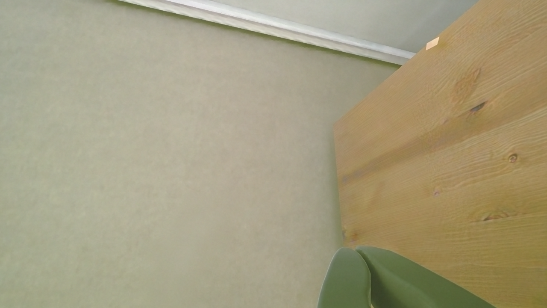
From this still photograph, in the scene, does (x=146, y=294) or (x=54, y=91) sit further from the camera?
(x=54, y=91)

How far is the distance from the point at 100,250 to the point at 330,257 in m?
0.455

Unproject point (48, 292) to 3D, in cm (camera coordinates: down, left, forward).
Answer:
(22.4, 36.3, 52.3)

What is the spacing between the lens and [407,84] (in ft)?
1.754

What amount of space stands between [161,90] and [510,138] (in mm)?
649

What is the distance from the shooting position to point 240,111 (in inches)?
30.65

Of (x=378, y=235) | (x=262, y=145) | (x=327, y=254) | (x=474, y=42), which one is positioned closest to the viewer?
(x=474, y=42)

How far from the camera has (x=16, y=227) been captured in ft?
1.782

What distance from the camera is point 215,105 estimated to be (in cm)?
76.0

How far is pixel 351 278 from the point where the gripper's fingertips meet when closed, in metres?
0.042

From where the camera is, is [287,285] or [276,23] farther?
[276,23]

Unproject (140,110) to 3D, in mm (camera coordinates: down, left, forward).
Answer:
(-93, 285, 695)

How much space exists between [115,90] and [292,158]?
0.418m

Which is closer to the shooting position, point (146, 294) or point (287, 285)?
point (146, 294)

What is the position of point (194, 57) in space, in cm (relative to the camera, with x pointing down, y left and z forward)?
(-23.5, 19.4, 79.4)

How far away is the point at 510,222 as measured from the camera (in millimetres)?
355

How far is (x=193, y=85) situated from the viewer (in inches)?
30.03

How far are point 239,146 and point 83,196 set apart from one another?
1.061 ft

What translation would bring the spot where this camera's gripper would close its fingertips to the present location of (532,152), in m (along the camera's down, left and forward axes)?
(-0.048, -0.237, 0.196)

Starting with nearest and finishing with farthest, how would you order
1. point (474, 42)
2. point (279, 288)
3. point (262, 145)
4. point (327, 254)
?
point (474, 42) < point (279, 288) < point (327, 254) < point (262, 145)

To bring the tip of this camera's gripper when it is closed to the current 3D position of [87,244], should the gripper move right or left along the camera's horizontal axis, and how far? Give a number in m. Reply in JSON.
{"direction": "left", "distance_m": 0.361}

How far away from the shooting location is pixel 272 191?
0.724 m

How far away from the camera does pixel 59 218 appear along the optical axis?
568 millimetres

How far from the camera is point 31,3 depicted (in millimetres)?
709

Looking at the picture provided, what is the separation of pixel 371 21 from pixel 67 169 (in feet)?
2.538

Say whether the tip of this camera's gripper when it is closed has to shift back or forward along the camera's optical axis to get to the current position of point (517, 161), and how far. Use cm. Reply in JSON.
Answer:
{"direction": "forward", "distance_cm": 20.9}

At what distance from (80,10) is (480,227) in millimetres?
882
